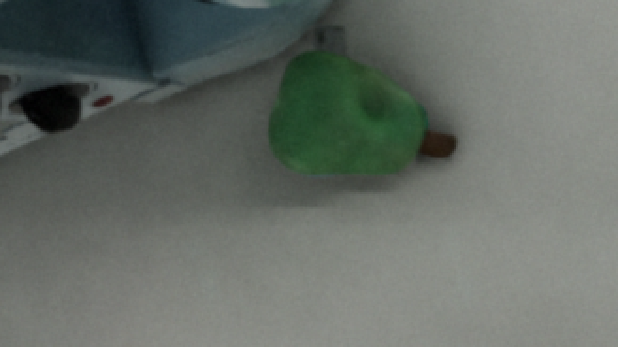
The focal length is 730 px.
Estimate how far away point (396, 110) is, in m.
0.37
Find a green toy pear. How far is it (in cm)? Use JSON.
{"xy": [313, 100], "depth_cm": 34.7}
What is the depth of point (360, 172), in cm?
37.5
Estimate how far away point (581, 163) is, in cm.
38.2
